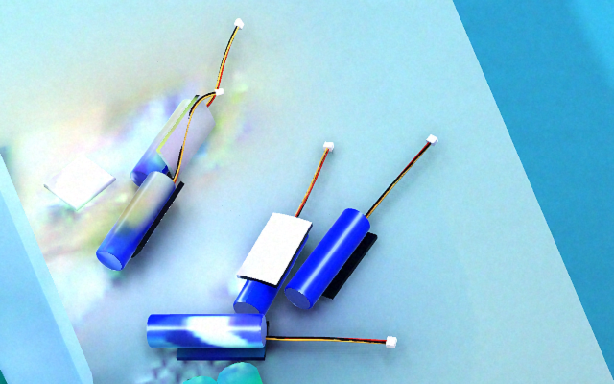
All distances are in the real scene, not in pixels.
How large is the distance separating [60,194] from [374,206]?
206 mm

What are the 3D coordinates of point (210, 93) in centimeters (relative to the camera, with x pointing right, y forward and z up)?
(-6.3, 100.3, 6.4)

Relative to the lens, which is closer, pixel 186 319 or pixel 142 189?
pixel 186 319

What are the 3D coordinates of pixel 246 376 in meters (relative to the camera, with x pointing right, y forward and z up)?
(-0.035, 0.881, -0.105)

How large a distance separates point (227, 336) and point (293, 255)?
0.064 m

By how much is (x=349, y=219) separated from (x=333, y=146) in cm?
8.1

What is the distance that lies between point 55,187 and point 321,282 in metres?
0.205

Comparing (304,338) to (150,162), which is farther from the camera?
(150,162)

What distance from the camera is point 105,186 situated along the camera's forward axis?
997mm

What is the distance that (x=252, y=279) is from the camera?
904mm

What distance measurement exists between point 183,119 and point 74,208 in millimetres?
91

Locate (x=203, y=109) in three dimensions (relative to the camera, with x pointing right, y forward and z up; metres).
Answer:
(-0.068, 1.010, 0.054)

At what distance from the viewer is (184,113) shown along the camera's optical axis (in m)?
0.998

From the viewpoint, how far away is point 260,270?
906 millimetres

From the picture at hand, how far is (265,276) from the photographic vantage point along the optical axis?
2.959 feet

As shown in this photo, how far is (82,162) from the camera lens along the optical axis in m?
1.012

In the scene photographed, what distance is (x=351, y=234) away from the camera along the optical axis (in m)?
0.921

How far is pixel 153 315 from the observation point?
89.9 centimetres

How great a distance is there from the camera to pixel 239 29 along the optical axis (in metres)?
1.058
